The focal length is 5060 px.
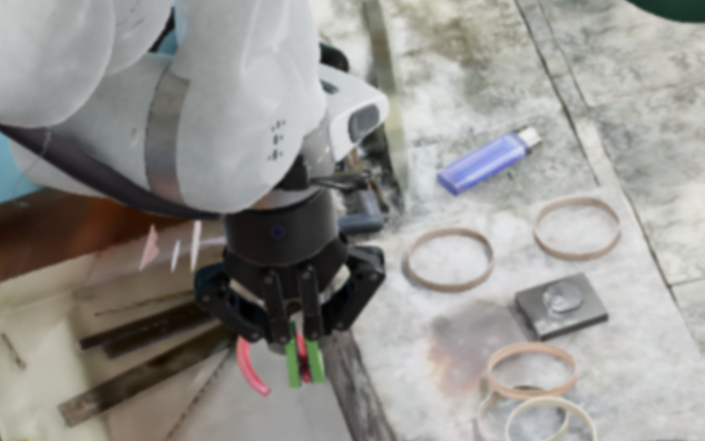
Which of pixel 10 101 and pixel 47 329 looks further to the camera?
pixel 47 329

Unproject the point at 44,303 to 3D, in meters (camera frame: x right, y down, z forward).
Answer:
(-0.233, 0.063, 3.841)

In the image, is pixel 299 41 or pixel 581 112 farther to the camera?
pixel 581 112

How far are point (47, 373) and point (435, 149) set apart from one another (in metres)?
0.360

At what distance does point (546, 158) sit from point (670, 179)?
92 millimetres

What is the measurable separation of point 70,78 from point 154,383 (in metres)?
0.974

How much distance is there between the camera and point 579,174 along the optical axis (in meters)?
3.616

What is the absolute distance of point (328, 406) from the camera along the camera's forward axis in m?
3.719

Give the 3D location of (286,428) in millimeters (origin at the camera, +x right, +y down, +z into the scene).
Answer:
(-49, 153, 3708)

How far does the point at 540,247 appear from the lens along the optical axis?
11.605 feet

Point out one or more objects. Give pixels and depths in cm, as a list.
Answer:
- dark metal block (556,302): 347.8 cm
- copper-coloured ring (512,347): 345.5 cm
- flat brown bar (221,339): 378.1 cm

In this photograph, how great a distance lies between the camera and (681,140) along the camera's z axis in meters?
3.637

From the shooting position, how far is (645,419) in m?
3.406

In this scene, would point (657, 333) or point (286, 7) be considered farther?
point (657, 333)

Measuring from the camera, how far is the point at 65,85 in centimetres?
280.5

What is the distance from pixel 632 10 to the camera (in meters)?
3.749

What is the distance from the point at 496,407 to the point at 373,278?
12.6cm

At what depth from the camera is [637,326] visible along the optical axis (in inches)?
136.80
